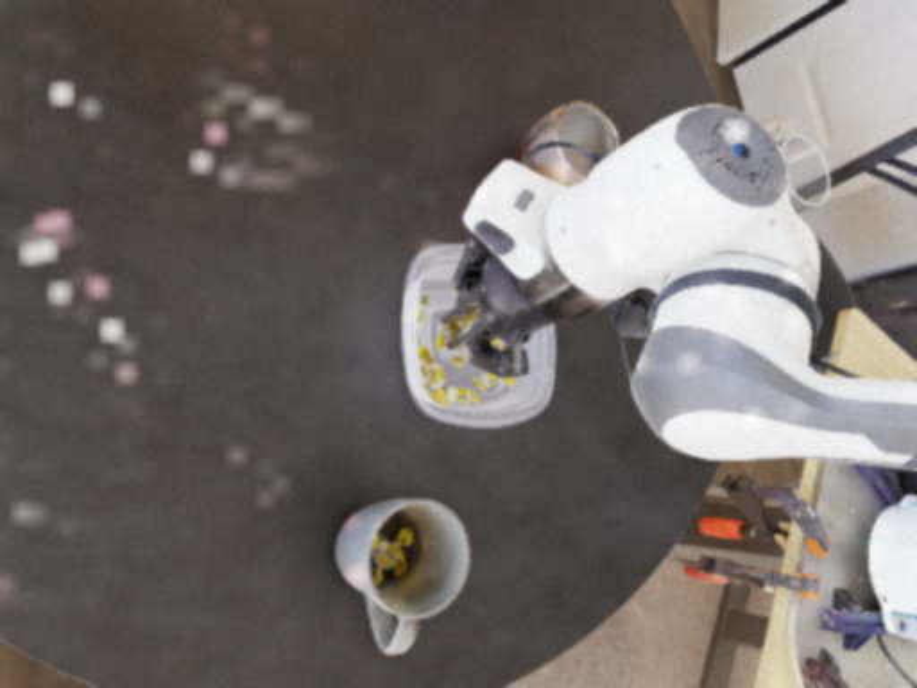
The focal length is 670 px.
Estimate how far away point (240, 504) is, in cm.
56.1
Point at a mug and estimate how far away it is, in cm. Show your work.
Pixel: (425, 584)
Endpoints: (377, 501), (435, 614)
Span in the image = sqrt((435 - 377)^2 + (614 - 501)^2) = 127 px
Real span: about 9.8 cm
Depth = focal length * real span / span in the image = 670 * 9.8 / 127 = 51.7 cm
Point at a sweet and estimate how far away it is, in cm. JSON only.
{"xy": [384, 552], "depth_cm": 57.4}
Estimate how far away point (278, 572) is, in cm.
56.8
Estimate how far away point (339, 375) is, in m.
0.621
